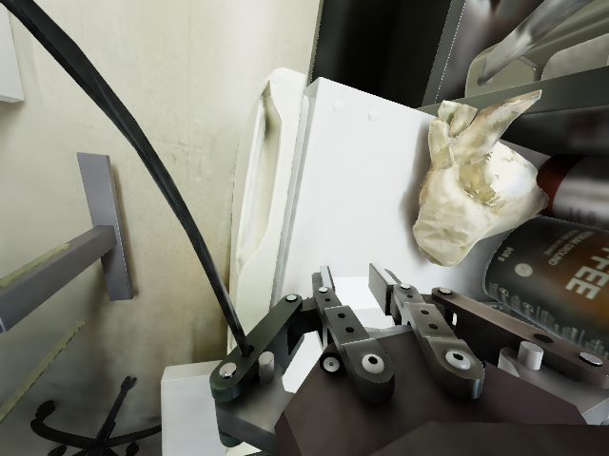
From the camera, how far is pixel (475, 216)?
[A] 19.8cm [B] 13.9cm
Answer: [A]
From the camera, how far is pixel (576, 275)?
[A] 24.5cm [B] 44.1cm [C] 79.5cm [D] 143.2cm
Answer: [A]
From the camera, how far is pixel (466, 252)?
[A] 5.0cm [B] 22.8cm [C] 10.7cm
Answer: [B]
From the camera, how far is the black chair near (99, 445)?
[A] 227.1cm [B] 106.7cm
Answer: [B]
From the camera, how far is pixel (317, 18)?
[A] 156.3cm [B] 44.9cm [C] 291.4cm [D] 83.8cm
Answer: [D]
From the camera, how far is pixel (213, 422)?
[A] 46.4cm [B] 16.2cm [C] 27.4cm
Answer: [A]
